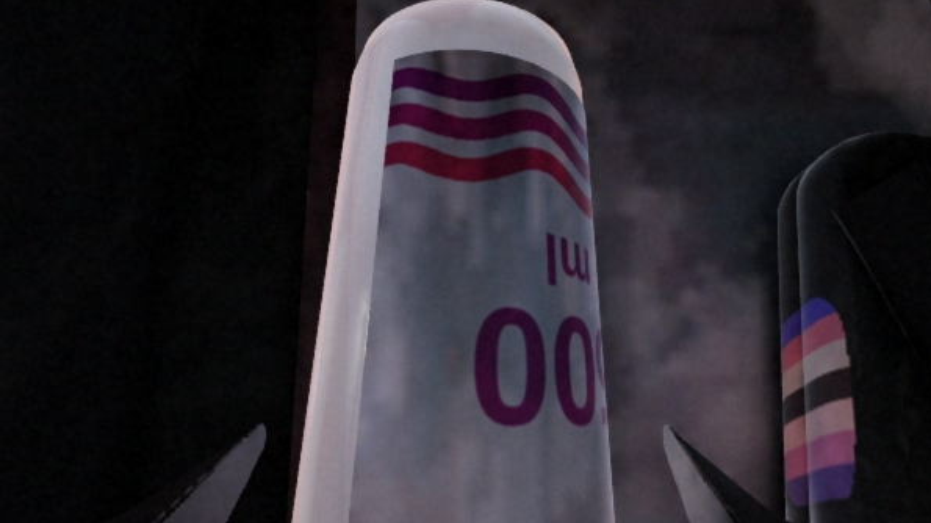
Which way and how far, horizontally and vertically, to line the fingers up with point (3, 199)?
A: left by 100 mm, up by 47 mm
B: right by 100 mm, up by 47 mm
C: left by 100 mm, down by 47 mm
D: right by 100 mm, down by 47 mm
A
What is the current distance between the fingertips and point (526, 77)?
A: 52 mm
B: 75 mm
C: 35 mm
B
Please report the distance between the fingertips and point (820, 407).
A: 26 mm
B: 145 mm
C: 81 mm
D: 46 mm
C
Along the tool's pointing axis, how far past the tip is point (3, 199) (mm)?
12 mm
